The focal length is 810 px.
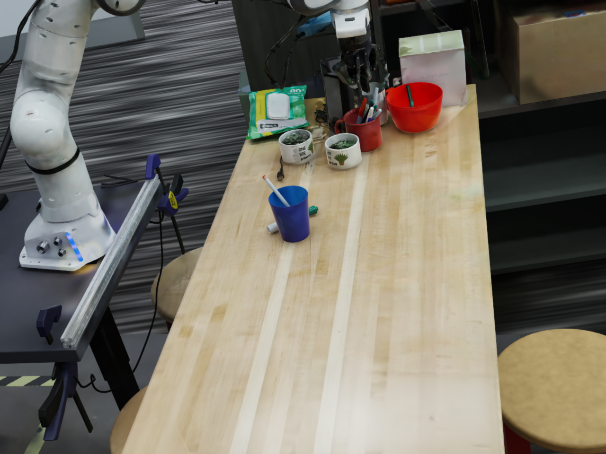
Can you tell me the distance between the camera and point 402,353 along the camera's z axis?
4.454ft

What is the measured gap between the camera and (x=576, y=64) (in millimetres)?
2470

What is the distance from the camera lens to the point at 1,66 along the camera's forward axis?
160.7 centimetres

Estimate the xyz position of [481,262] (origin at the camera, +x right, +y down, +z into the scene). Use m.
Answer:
(0.337, 0.066, 1.521)

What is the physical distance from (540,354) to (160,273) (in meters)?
0.958

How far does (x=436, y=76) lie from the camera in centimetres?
201.2

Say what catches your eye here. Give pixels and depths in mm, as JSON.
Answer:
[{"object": "blue cup", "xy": [287, 225], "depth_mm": 1644}, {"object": "white succulent pot", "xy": [298, 144], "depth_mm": 1905}, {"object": "white box", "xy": [434, 50], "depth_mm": 1979}]

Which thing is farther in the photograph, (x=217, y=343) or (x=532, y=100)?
(x=532, y=100)

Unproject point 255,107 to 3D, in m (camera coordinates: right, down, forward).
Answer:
(-0.126, -0.318, 2.141)

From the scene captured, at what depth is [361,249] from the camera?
5.304 ft

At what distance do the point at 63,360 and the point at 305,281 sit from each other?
1.649ft

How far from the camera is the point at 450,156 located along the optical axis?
1.854 meters

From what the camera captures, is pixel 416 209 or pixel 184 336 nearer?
pixel 184 336

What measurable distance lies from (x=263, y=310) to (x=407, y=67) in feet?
2.671

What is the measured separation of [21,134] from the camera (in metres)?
1.552

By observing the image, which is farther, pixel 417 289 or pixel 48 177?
pixel 48 177

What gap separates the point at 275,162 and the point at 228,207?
0.673 feet

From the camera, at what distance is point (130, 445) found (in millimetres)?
1288
